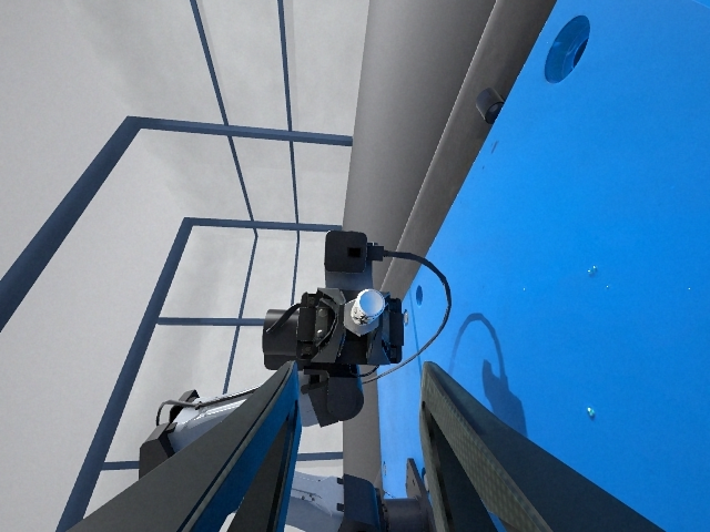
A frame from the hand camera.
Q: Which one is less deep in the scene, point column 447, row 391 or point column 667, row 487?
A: point column 447, row 391
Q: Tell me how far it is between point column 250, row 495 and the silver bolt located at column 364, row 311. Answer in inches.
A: ~3.5 inches
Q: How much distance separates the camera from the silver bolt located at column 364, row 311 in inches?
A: ~5.8 inches
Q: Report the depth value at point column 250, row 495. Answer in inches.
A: ~2.8 inches
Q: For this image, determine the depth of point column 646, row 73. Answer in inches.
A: ~6.0 inches
